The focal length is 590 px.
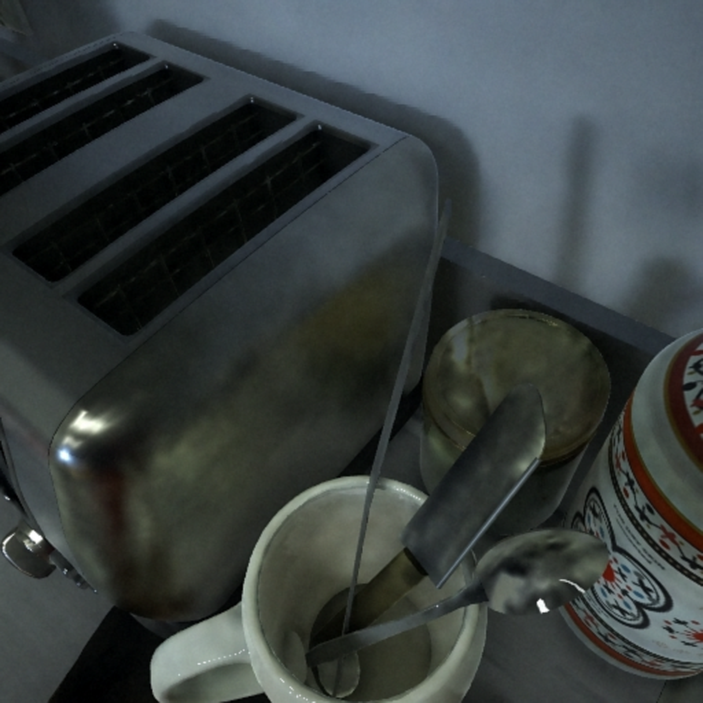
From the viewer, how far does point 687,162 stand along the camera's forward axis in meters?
0.24

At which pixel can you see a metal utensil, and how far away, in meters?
(375, 470), 0.236 meters

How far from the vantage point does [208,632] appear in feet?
0.75

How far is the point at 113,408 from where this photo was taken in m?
0.20

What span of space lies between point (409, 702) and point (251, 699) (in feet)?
0.39

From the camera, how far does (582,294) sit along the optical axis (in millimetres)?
323

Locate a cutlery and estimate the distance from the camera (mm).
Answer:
(497, 575), 217 mm

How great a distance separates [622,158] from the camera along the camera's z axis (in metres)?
0.26

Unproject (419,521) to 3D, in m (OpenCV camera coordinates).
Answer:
(0.027, 0.068, 0.239)

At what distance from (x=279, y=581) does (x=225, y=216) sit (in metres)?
0.18

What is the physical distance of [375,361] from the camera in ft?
1.02

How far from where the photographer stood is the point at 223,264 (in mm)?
235

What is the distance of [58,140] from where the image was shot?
1.039ft

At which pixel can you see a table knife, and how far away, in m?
(479, 500), 0.222 m

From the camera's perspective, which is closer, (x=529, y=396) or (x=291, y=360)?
(x=529, y=396)

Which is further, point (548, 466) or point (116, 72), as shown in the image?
point (116, 72)

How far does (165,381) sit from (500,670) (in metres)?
0.23

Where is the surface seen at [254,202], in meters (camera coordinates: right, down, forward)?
(-0.048, -0.074, 0.294)

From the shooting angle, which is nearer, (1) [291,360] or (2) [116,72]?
(1) [291,360]
